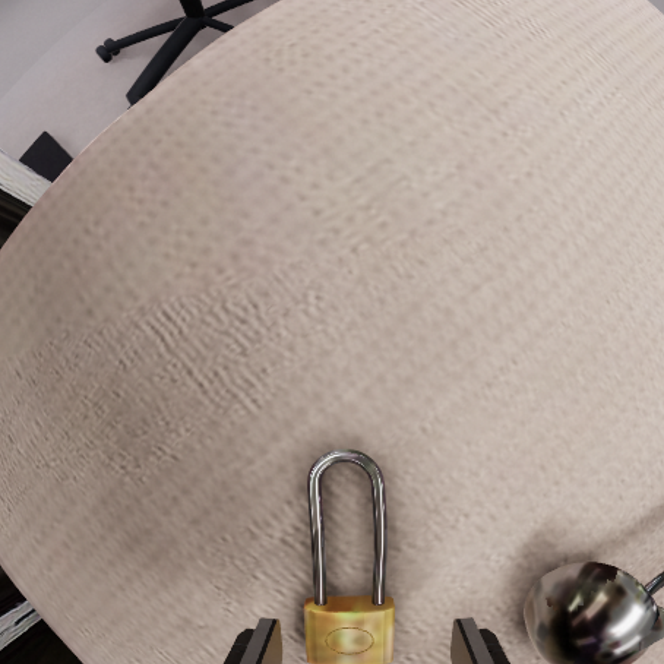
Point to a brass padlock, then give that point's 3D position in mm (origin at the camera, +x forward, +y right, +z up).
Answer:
[370,626], at (142, 14, -122)

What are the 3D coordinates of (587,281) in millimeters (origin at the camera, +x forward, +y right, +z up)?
(166, 117, 24)

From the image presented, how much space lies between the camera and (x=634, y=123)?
17.3 centimetres

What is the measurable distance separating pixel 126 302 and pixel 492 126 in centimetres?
19.2

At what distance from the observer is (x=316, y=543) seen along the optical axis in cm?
15.2

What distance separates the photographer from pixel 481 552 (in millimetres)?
156

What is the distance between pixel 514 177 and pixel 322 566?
19.2cm

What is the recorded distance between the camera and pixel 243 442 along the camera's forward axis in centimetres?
16.7

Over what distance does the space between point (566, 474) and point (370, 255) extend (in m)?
0.131

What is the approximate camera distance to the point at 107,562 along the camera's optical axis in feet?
0.539

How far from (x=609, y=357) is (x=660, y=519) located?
0.095 m

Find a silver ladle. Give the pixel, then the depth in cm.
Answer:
[593, 632], 11.0 cm

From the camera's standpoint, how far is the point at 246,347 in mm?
171

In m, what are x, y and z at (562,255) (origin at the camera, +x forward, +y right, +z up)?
(0.168, 0.104, 0.036)

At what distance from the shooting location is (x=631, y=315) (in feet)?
0.534

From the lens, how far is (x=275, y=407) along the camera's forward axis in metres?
0.168

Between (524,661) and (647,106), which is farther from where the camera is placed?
(647,106)
